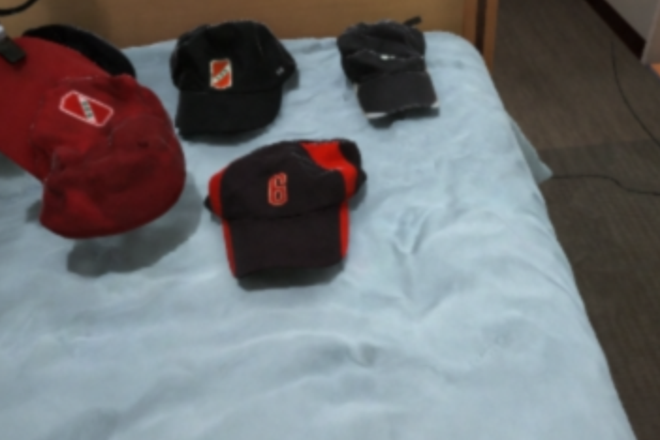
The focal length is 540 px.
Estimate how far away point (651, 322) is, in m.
1.494
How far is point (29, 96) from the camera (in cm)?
62.2
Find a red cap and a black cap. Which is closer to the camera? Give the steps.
Red cap: at (91, 157), depth ~ 60.3 cm
Black cap: at (217, 76), depth ~ 87.8 cm
Depths: 60.3 < 87.8
Closer: red cap
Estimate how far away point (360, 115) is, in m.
0.884
